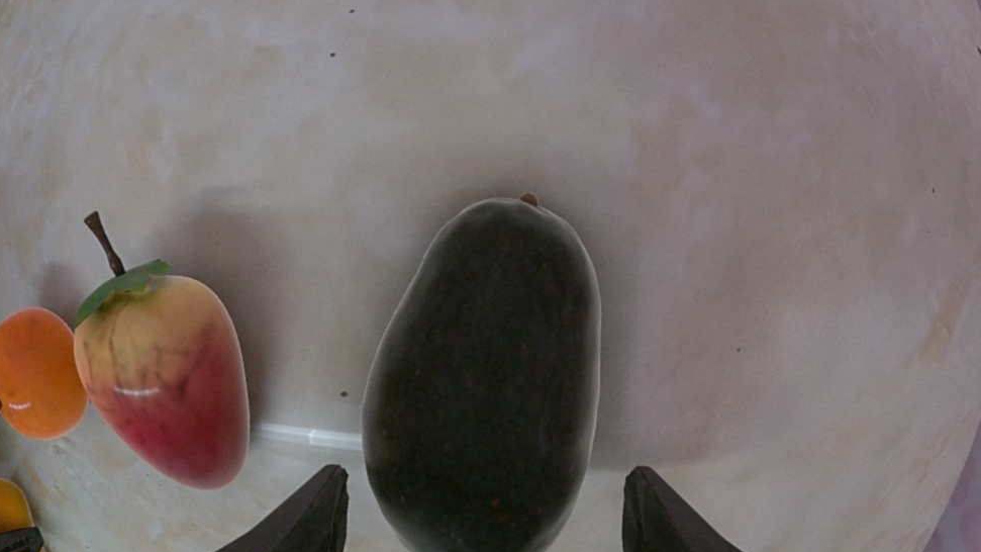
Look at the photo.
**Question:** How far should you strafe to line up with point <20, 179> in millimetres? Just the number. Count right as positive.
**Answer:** -208

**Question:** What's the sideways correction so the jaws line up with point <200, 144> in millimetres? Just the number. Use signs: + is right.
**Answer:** -87

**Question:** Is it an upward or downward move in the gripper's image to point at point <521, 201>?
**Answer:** up

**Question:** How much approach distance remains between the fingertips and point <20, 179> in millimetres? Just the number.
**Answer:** 43

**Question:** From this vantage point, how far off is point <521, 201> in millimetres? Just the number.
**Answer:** 85

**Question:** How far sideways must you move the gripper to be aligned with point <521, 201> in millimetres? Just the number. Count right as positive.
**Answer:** +5

